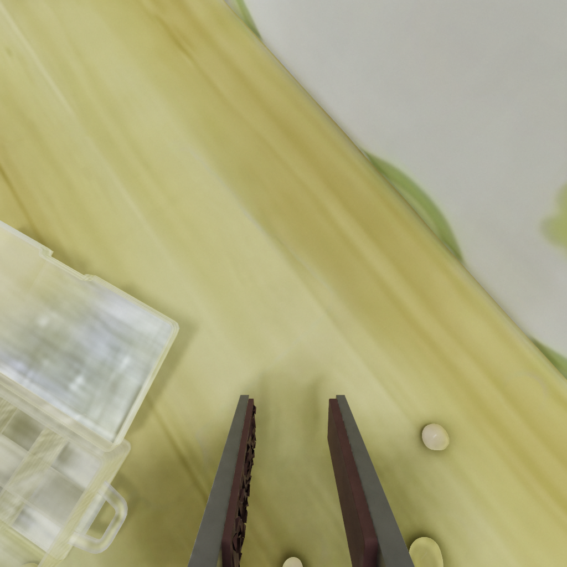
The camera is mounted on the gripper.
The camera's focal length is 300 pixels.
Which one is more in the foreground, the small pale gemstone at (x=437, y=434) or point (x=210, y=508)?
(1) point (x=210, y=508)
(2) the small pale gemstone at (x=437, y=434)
1
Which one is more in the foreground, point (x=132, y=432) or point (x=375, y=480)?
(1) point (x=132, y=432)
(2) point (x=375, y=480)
2
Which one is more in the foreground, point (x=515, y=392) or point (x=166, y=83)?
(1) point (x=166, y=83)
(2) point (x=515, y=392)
2
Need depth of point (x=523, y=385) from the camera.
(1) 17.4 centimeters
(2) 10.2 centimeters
1
